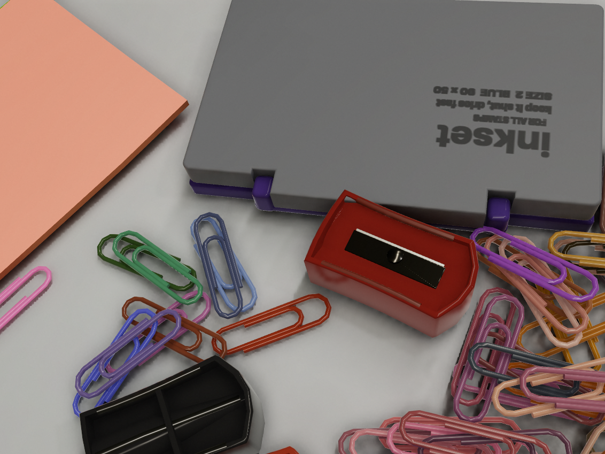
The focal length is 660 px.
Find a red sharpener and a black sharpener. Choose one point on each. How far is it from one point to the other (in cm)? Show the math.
Red sharpener: pixel (415, 286), depth ≈ 14.2 cm
Black sharpener: pixel (139, 426), depth ≈ 13.7 cm
Difference in the image plane ≈ 6.5 cm
Depth difference = 14.2 − 13.7 = 0.5 cm
Total distance = √(difference in the image plane² + depth difference²) = √(6.5² + 0.5²) = 6.5 cm
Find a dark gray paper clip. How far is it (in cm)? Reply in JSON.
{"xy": [552, 362], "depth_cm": 13.5}
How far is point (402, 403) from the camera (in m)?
0.14
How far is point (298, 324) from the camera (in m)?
0.15
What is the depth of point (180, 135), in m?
0.18
